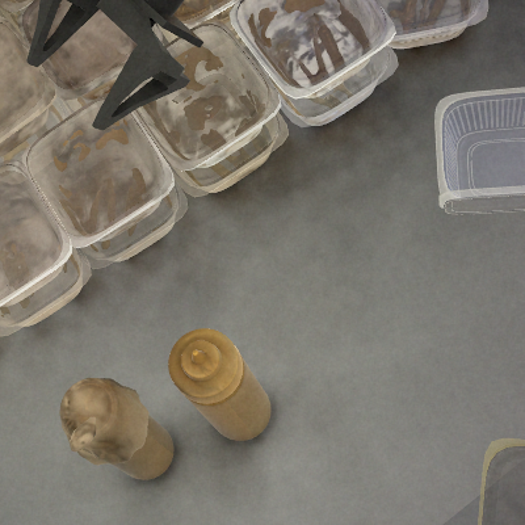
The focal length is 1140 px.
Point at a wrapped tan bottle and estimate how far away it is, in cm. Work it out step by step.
Position in the image: (146, 450)
Edges: (100, 464), (136, 389)
Apparent size = √((136 − 100)² + (464 − 389)²) = 83 px
Actual size ≈ 6.8 cm
Depth = focal length × actual size / apparent size = 1140 × 6.8 / 83 = 93.4 cm
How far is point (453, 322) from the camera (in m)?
1.036
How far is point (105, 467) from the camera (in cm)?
108.2
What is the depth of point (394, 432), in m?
1.018
